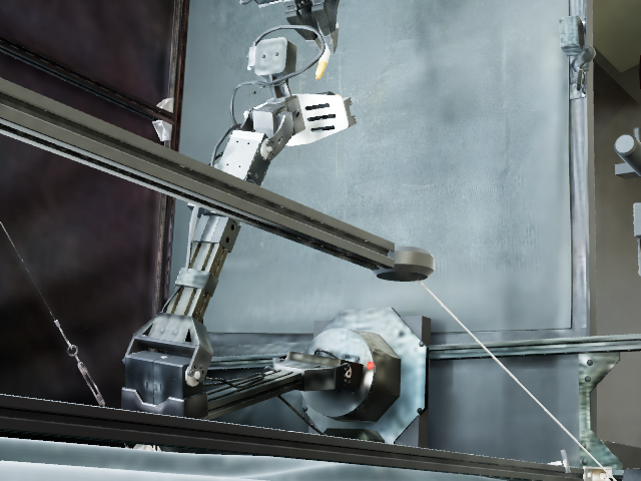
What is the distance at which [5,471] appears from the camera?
31.3 centimetres

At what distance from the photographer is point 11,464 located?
333 mm

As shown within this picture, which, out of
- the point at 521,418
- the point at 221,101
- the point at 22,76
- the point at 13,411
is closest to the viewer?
the point at 13,411

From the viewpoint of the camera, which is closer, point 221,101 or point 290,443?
point 290,443

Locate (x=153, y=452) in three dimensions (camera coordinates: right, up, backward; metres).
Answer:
(-0.136, -0.173, -0.913)

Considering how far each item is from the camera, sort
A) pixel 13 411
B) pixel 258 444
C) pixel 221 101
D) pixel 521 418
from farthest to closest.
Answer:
pixel 221 101, pixel 521 418, pixel 258 444, pixel 13 411

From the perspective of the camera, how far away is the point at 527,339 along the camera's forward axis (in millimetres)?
1533

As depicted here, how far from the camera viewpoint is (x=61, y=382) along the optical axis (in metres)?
1.720

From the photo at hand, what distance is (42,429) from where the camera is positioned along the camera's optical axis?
2.183ft

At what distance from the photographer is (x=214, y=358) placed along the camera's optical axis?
1802mm

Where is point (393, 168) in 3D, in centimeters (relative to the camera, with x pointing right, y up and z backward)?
(11.1, 11.0, -171.2)

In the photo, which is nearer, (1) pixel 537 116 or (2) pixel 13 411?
(2) pixel 13 411

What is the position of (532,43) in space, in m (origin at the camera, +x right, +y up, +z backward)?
(0.308, 0.287, -1.625)

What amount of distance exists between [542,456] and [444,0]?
27.89 inches

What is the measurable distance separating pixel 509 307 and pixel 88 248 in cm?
68.4

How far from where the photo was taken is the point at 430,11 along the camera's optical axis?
173.6 centimetres

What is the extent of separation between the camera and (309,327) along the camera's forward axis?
1733mm

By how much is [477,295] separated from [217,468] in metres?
0.722

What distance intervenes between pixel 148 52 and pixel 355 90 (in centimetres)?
41.0

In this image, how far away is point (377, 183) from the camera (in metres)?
1.723

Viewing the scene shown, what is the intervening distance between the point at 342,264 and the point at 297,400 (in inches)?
8.69

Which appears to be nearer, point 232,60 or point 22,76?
point 22,76

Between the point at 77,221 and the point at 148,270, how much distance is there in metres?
0.184
